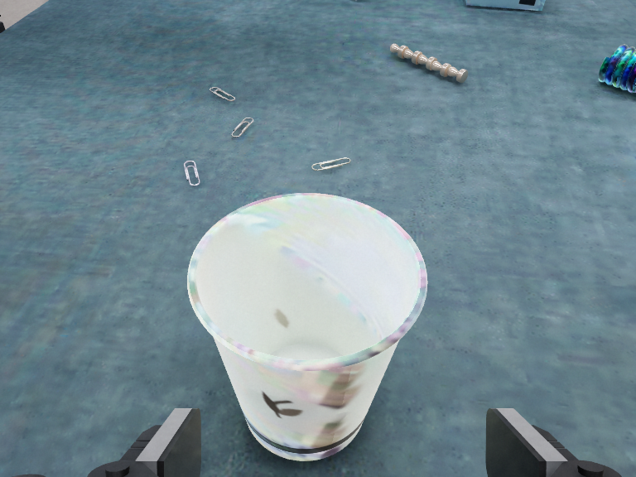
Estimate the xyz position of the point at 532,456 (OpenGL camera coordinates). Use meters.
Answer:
(0.050, -0.051, -0.122)

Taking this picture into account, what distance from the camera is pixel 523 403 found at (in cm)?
23.4

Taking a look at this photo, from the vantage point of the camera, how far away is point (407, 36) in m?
0.537

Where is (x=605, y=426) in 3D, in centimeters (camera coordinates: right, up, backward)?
(12.5, -8.2, -22.7)

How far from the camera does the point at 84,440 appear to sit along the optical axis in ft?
0.710

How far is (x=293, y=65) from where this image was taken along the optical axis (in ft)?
1.577

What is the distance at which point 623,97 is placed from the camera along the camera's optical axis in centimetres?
45.1

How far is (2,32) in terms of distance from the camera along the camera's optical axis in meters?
0.518

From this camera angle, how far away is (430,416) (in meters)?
0.228

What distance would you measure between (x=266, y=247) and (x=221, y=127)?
21.8 cm

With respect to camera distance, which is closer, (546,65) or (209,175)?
(209,175)

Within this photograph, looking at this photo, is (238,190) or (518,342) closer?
(518,342)

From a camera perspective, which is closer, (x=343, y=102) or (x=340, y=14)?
(x=343, y=102)

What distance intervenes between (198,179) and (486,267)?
18.9 cm

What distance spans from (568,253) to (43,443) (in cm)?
28.5

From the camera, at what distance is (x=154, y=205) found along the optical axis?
328 mm

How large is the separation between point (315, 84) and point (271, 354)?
0.931 ft
